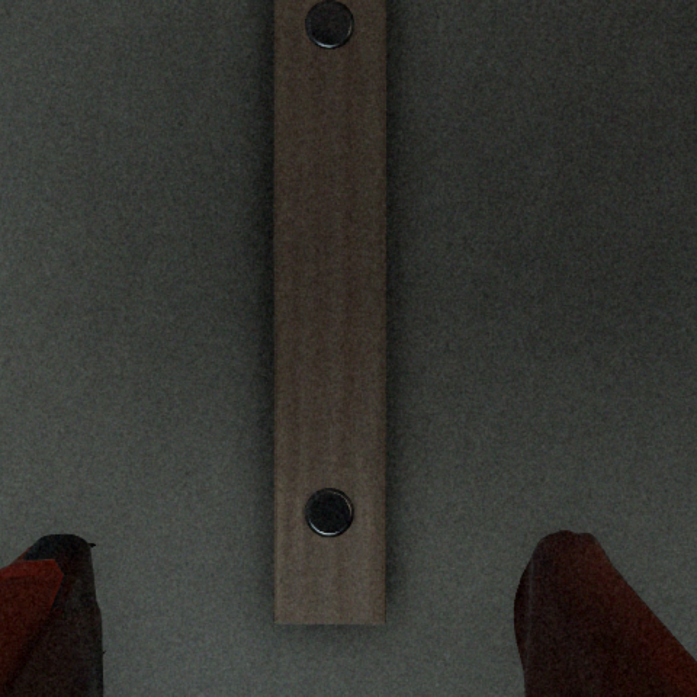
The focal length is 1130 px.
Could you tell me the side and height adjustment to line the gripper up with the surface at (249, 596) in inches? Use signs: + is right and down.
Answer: [-0.4, 1.3]
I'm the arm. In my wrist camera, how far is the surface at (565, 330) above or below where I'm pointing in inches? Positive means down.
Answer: -0.2
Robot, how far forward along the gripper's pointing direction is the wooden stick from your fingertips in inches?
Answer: 2.0
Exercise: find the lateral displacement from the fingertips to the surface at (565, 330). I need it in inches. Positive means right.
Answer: 1.5
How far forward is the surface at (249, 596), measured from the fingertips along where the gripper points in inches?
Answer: 1.5
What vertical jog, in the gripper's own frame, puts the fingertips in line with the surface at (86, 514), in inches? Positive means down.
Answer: 0.8
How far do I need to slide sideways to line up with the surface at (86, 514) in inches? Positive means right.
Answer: -1.4
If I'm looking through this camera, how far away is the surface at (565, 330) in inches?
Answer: 7.0
